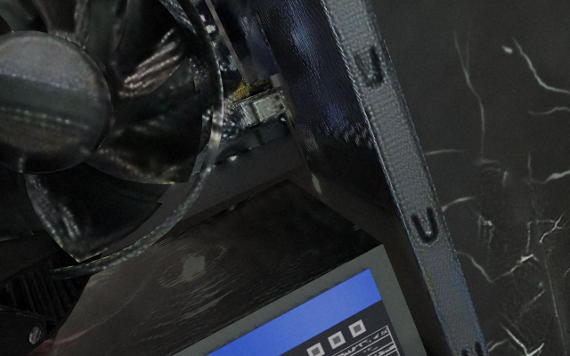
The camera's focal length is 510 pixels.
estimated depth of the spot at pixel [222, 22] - 11 inches
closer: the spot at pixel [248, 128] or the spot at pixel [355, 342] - the spot at pixel [355, 342]
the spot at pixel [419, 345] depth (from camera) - 8 inches
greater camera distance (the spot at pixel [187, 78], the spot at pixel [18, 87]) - the spot at pixel [187, 78]
